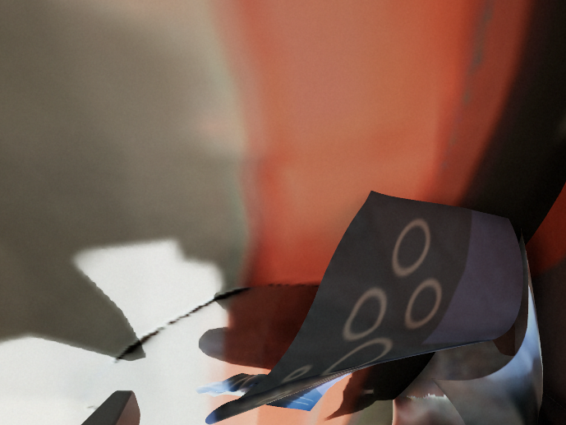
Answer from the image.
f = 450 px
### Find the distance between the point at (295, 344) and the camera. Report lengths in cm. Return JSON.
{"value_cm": 8.2}

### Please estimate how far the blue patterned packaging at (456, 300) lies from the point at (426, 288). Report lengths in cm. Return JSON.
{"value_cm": 0.7}

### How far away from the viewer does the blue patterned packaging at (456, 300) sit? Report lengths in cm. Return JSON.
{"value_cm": 9.0}

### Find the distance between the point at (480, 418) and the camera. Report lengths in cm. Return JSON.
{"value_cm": 8.6}

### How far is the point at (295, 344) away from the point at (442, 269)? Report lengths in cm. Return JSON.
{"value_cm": 3.2}

